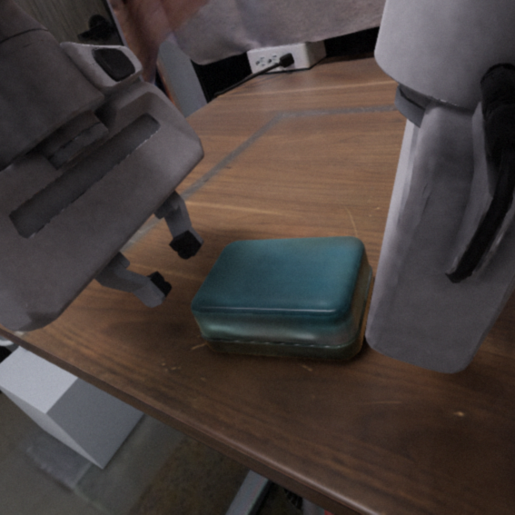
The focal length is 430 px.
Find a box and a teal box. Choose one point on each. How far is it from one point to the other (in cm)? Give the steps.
Box: at (252, 348), depth: about 28.6 cm
Teal box: at (284, 302), depth: about 26.4 cm
Difference across the image: about 3.9 cm
Depth difference = 28.6 - 26.4 = 2.2 cm
Total distance = sqrt(difference across the image^2 + depth difference^2) = sqrt(3.9^2 + 2.2^2) = 4.5 cm
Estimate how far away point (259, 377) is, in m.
0.280
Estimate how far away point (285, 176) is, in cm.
49.6
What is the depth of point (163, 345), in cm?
32.9
